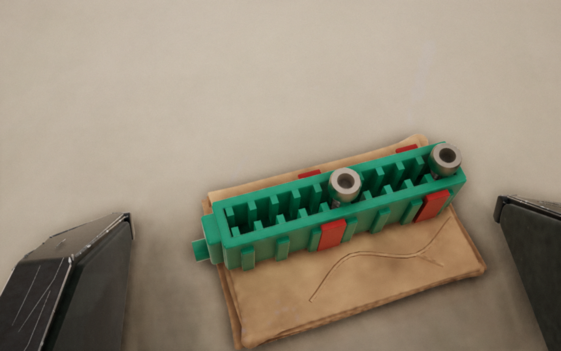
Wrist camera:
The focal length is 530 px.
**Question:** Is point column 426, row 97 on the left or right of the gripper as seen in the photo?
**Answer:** Right

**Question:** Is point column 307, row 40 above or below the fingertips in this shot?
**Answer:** Above

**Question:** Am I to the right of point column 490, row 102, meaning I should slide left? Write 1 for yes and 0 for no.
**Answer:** 0

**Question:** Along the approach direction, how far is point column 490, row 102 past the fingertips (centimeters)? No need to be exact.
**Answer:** Approximately 3 cm

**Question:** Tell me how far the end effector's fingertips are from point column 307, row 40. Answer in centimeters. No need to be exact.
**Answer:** Approximately 5 cm

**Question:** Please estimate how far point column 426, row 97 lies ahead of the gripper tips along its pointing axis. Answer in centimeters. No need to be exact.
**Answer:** Approximately 3 cm

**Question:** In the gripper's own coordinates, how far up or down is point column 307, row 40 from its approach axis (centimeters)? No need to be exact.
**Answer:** Up: 2 cm

